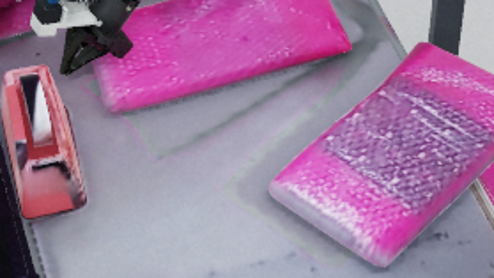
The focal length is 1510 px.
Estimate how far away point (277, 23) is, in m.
2.149
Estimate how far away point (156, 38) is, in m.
2.150
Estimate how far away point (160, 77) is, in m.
2.099
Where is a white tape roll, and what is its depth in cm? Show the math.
Position in the image: (32, 103)
Edge pixels: (28, 74), (44, 145)
Size in pixels = sqrt((44 - 28)^2 + (145 - 74)^2) = 73 px
Real size: about 9.6 cm
Distance = focal length * real size / size in pixels = 1510 * 9.6 / 73 = 198.6 cm
